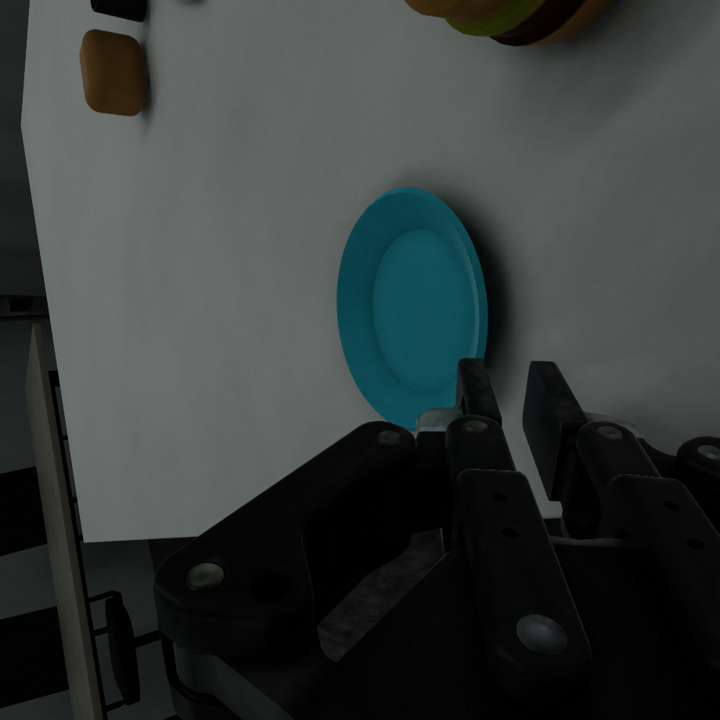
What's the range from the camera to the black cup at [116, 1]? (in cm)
around 49.8 centimetres
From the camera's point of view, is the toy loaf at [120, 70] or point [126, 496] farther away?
point [126, 496]
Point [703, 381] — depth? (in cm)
around 15.5 centimetres
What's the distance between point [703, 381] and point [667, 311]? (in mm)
around 21 millimetres
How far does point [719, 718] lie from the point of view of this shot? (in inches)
around 2.7 inches
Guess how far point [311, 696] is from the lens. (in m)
around 0.073 metres
